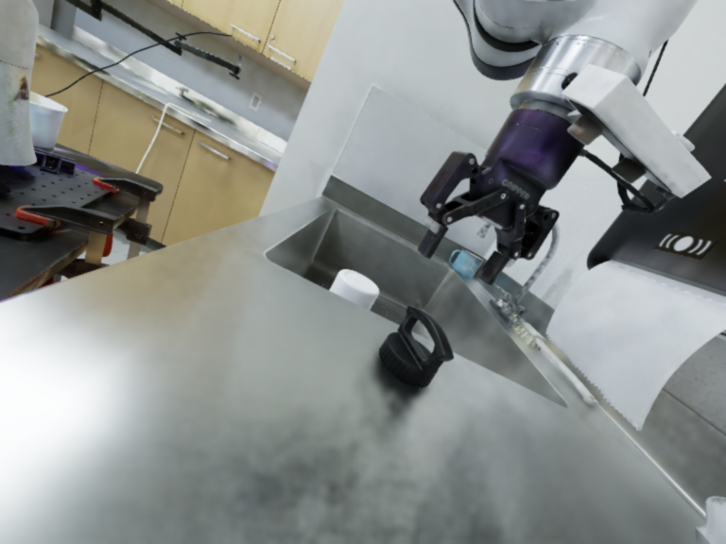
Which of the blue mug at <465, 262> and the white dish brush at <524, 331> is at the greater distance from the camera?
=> The blue mug.
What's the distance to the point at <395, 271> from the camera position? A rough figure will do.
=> 123 centimetres.
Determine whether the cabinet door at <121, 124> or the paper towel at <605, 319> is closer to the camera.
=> The paper towel.
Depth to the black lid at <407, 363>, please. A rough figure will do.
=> 31 centimetres.
